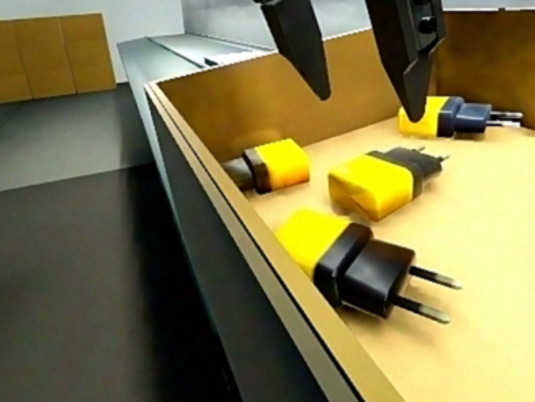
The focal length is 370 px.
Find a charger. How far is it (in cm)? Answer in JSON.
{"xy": [401, 179], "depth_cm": 19.6}
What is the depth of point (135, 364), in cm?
115.4
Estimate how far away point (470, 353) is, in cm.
12.6
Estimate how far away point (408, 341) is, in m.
0.135
